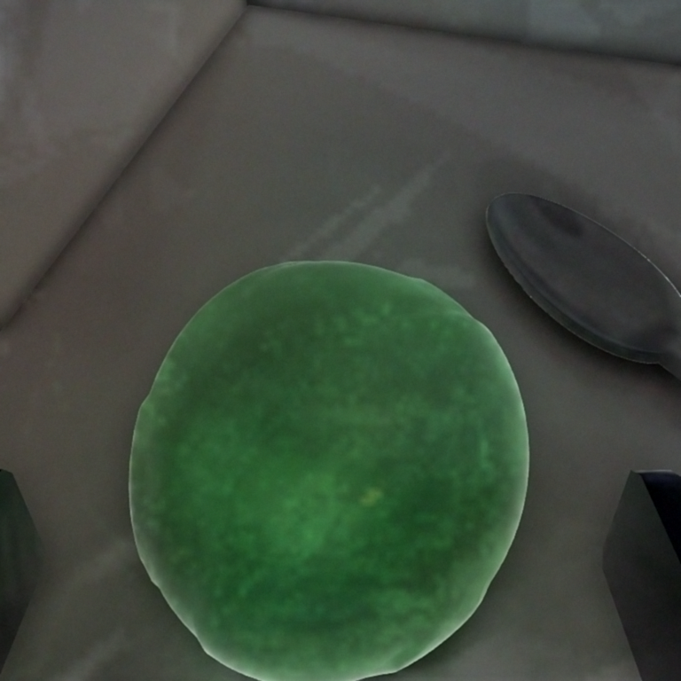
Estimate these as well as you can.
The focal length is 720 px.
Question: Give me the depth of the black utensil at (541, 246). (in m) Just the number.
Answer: 0.190

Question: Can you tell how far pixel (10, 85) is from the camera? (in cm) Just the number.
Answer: 16.0

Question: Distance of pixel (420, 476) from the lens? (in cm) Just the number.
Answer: 9.2

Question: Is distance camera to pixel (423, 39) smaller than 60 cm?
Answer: Yes.

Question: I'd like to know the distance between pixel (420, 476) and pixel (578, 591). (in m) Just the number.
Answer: 0.062

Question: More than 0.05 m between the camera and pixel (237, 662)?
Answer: Yes.

